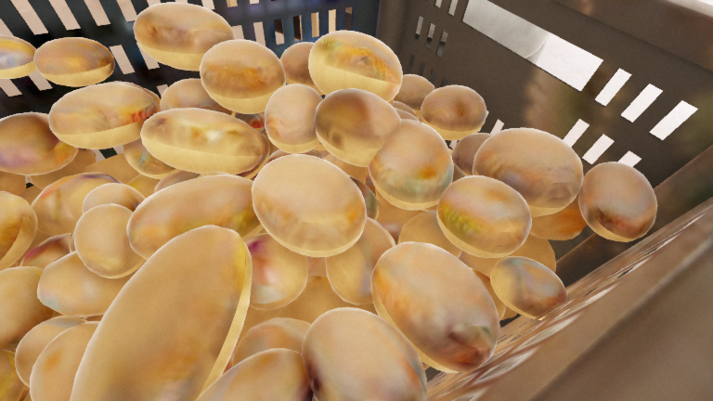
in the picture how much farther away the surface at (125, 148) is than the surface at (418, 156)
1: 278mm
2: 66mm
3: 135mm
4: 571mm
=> 2
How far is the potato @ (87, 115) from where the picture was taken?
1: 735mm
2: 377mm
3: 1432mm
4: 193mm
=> 4
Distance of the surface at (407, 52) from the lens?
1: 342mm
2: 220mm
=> 1
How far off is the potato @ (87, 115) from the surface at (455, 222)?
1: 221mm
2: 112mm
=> 1
